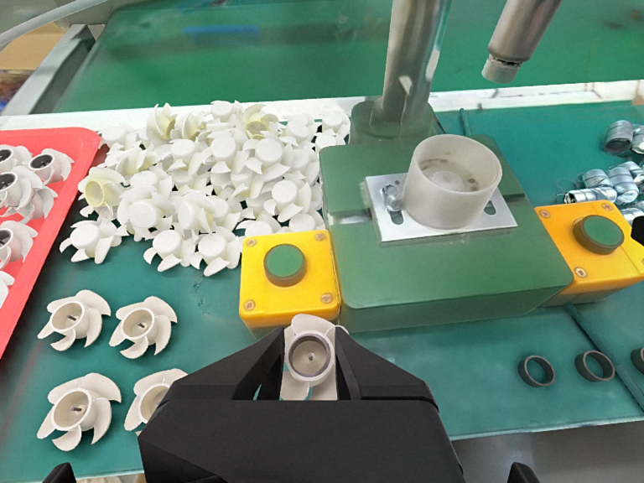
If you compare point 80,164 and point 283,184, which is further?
point 80,164

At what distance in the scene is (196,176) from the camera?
32.5 centimetres

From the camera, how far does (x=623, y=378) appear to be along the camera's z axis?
23.2 centimetres

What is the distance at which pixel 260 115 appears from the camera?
32.9 cm

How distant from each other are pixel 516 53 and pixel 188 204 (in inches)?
9.51

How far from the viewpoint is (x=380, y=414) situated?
0.245ft

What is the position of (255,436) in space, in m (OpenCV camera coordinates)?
(-0.015, 0.044, 0.071)

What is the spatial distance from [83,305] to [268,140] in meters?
0.200

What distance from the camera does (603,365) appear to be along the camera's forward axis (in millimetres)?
238

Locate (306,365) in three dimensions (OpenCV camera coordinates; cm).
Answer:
(-0.8, 6.6, 16.7)

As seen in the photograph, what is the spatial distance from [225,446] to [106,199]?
28.2 cm

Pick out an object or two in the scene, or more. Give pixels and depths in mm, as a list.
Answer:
- finished impeller (15, 180): 282 mm
- steel press ram (517, 28): 128 mm
- white impeller (76, 415): 216 mm
- dark grey ring (521, 371): 234 mm
- heaped impeller (177, 248): 276 mm

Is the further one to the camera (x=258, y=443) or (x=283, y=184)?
(x=283, y=184)

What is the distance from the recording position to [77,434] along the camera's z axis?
0.666 feet

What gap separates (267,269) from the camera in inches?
8.32

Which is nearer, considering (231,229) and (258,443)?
(258,443)

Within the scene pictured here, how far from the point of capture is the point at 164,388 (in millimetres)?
223

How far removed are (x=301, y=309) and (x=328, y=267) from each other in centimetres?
3.6
